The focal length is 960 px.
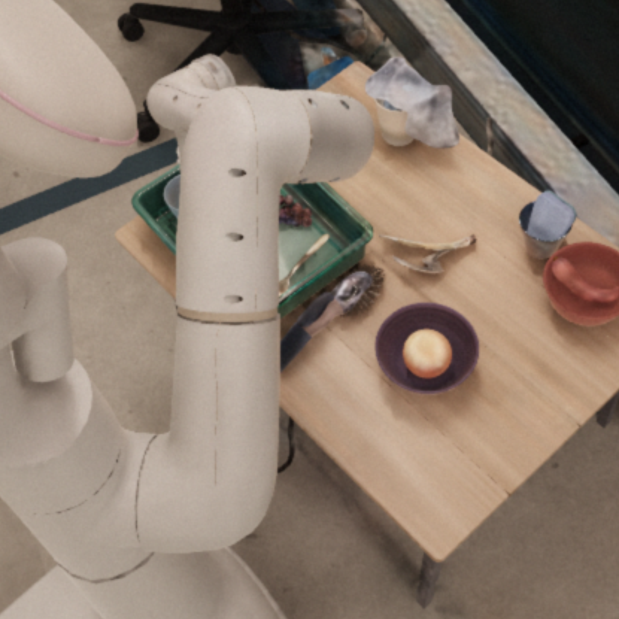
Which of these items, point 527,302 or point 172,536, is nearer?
point 172,536

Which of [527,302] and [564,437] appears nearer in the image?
[564,437]

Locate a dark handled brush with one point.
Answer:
[308, 325]

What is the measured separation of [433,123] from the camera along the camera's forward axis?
1654 mm

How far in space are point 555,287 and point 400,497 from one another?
1.419ft

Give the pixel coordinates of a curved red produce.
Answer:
(567, 270)

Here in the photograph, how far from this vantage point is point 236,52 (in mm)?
2431

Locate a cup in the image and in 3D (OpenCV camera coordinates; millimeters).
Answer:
(393, 136), at (150, -311, 1714)

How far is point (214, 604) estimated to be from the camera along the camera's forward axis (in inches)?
57.55

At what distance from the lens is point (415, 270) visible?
1.596 m

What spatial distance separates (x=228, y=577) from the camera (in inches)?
60.57

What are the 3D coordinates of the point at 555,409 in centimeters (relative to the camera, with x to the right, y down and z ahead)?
(36.9, 15.0, 144.7)

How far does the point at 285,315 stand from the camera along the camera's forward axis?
1561 millimetres

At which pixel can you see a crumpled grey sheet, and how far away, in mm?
[433, 114], 1647 mm

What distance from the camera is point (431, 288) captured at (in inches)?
62.02

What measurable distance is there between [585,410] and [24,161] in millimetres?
1060

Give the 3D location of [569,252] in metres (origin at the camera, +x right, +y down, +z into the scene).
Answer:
(0.416, -0.091, 1.532)

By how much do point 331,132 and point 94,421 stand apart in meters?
0.391

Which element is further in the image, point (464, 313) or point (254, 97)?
point (464, 313)

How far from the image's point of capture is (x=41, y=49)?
0.594 m

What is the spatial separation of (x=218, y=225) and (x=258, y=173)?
67mm
